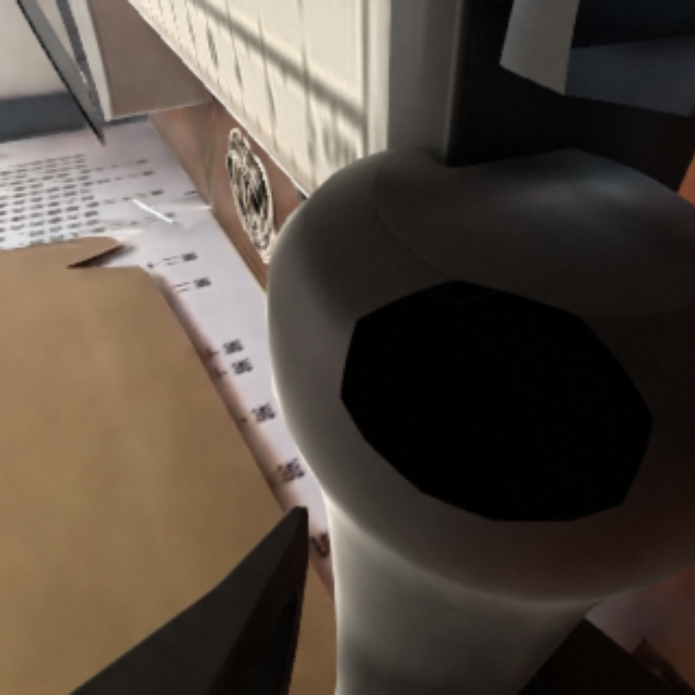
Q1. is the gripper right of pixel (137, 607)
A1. yes

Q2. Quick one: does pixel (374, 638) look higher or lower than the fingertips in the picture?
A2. lower

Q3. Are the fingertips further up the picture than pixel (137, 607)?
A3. yes

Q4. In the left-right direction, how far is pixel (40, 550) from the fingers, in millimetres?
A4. left 108 millimetres

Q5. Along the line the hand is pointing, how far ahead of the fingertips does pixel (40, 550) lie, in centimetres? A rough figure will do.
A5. 4 centimetres

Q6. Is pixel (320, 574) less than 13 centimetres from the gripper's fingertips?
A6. yes

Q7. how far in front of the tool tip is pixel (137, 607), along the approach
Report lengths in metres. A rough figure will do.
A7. 0.02 metres

